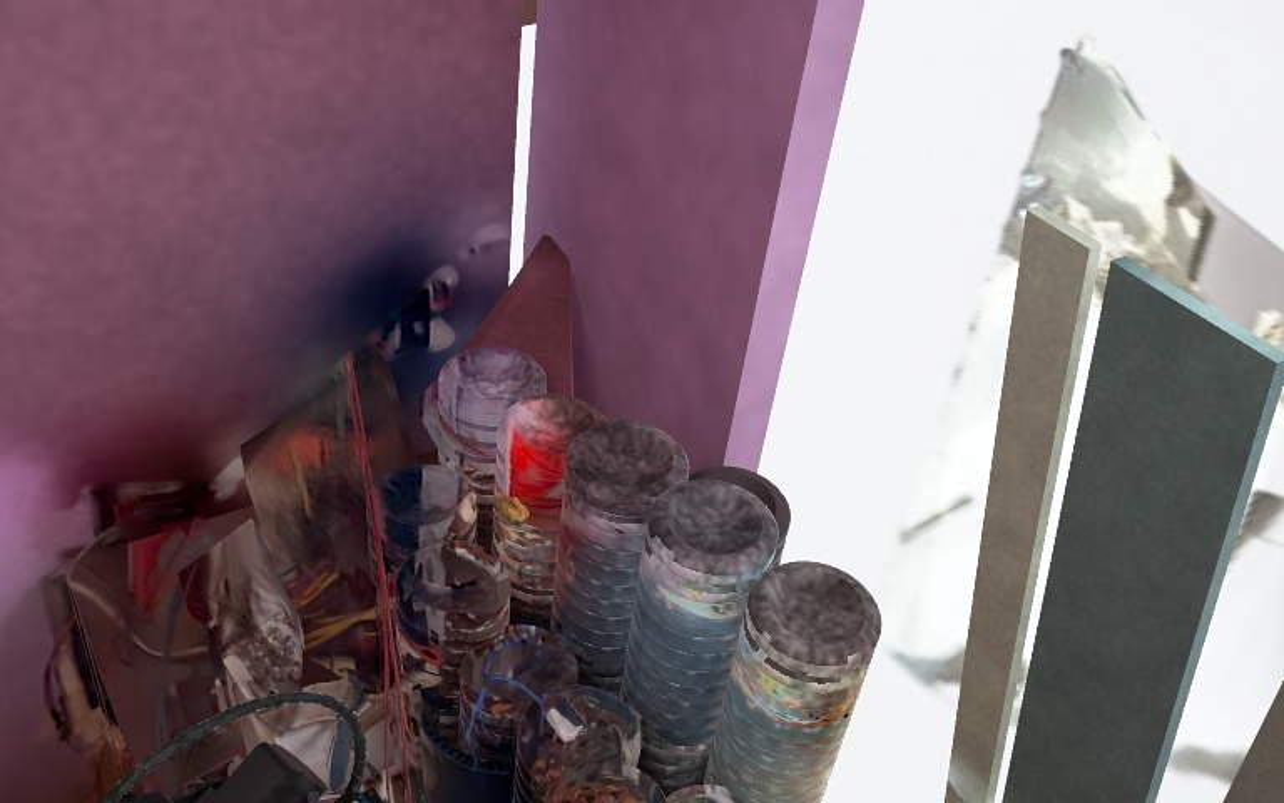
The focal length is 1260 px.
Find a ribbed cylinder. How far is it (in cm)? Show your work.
Location: (803, 698)
Endpoints: (730, 669), (855, 700)
Apparent size = sqrt((855 - 730)^2 + (700 - 669)^2) = 129 px
Physical size ≈ 12.7 cm
Depth = focal length * physical size / apparent size = 1260 * 12.7 / 129 = 124.0 cm
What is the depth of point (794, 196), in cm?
134.2
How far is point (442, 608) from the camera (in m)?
1.415
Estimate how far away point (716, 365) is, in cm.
152.5
